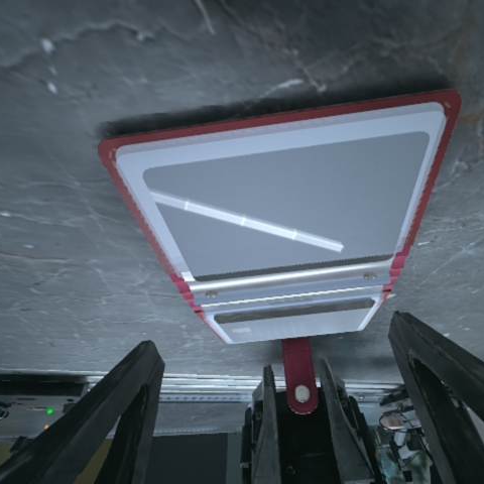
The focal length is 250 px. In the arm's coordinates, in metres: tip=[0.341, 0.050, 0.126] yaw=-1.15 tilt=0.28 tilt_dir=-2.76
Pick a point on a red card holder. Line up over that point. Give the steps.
Red card holder: pixel (280, 185)
Going straight down, the gripper lands at: (271, 281)
Error right in the picture ≈ 0.007 m
Error up in the picture ≈ 0.052 m
Picture right, in the arm's axes = (cos(yaw), sin(yaw)) = (cos(-1.15), sin(-1.15)) = (0.408, -0.913)
Picture up, in the arm's axes = (-sin(yaw), cos(yaw)) = (0.913, 0.408)
Move = error right × picture right + error up × picture up = 0.007 × (0.408, -0.913) + 0.052 × (0.913, 0.408) = (0.050, 0.015) m
Goal = tip + move = (0.341, 0.050) + (0.050, 0.015) = (0.391, 0.065) m
Length of the move = √(0.050² + 0.015²) = 0.052 m
Lined up before moving (within 0.02 m)? 0.052 ≥ 0.02, so no
